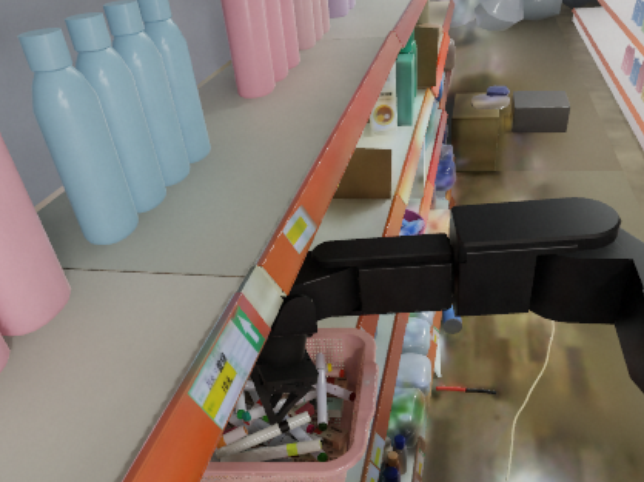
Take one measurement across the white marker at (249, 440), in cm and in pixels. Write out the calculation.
Physical size ~ 13.0 cm
Opposite edges: (215, 455), (309, 415)
Apparent size = sqrt((309 - 215)**2 + (455 - 415)**2) = 102 px
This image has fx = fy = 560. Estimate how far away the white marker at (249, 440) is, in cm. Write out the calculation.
Depth = focal length * physical size / apparent size = 560 * 13.0 / 102 = 71.4 cm
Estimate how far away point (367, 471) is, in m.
1.189
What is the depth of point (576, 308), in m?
0.594
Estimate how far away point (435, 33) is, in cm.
198.9
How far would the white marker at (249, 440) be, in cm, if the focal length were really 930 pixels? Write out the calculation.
Depth = focal length * physical size / apparent size = 930 * 13.0 / 102 = 118.5 cm
